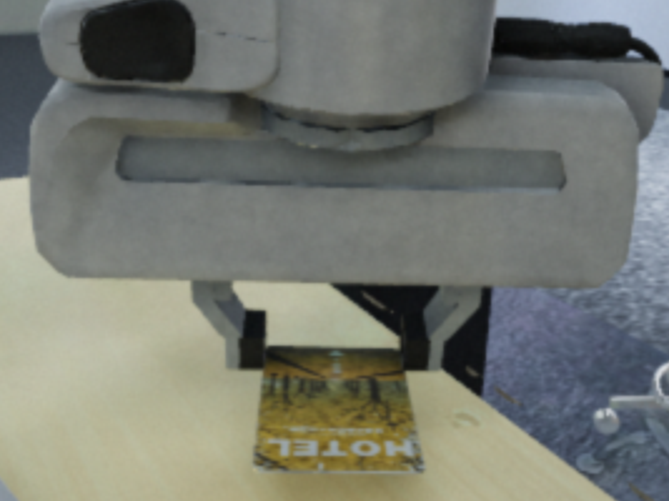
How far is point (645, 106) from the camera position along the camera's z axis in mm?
282

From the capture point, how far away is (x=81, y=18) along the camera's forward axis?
0.238 meters

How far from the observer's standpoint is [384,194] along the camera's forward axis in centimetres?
28.3

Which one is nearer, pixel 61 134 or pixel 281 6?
pixel 281 6

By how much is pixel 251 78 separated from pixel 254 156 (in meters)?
0.042

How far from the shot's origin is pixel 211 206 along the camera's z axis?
11.19 inches

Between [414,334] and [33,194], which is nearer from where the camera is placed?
[33,194]

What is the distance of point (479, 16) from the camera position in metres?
0.242

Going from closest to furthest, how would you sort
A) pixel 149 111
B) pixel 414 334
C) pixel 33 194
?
pixel 149 111 < pixel 33 194 < pixel 414 334

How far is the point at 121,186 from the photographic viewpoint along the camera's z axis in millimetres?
280

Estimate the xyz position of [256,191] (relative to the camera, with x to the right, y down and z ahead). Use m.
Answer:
(-0.025, -0.019, 0.282)

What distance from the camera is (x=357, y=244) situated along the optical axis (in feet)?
0.959

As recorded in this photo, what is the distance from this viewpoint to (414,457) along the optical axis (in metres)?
0.280

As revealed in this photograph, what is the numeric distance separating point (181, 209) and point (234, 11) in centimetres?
7.6

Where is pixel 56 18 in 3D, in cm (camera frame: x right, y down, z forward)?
(-7.4, -6.2, 23.8)

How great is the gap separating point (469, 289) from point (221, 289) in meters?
0.088

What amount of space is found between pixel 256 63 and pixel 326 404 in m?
0.128

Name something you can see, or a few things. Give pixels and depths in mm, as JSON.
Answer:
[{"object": "card", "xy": [321, 409], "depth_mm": 306}]
